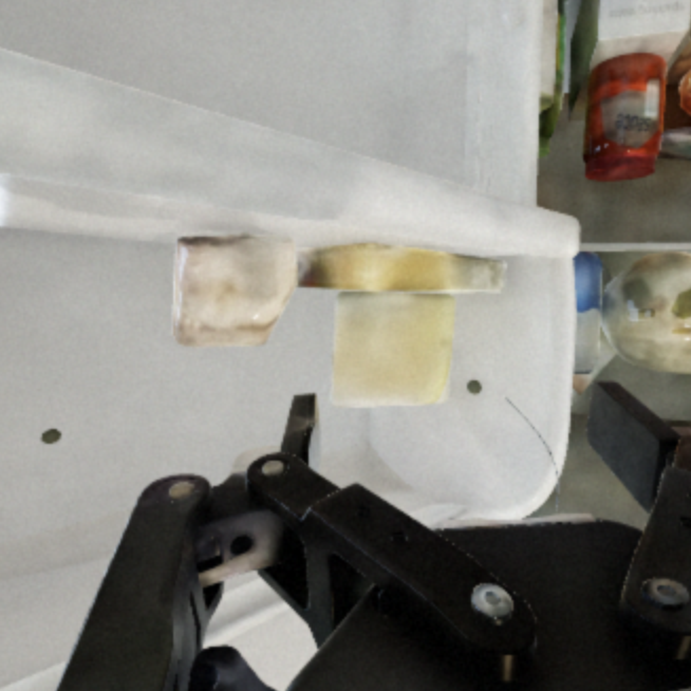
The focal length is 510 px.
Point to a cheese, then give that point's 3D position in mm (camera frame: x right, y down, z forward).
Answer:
(377, 265), at (12, -30, 190)

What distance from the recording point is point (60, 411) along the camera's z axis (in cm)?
21.2

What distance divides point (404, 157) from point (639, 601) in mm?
299

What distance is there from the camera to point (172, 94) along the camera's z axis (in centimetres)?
22.8

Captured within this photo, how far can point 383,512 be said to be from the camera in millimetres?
92

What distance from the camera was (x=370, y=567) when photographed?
8.3 centimetres

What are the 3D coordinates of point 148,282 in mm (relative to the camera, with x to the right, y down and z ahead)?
(-85, -29, 230)

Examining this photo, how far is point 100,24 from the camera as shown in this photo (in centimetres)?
20.7

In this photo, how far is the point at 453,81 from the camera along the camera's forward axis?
0.984 ft

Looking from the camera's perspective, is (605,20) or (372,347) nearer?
(372,347)

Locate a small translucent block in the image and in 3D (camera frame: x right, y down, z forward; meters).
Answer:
(227, 305), at (-0.040, -0.014, 0.180)

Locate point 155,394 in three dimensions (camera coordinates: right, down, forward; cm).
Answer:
(-8.4, 2.1, 23.7)

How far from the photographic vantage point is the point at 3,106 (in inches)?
3.36

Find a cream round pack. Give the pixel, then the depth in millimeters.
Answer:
(670,288), 460 millimeters

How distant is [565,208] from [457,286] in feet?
2.582

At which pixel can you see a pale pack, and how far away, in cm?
(383, 347), 19.4 cm

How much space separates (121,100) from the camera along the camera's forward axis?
3.84 inches

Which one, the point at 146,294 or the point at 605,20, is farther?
the point at 605,20

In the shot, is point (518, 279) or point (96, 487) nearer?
point (96, 487)

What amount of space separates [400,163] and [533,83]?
0.302ft

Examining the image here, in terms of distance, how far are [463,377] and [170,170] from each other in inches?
8.07
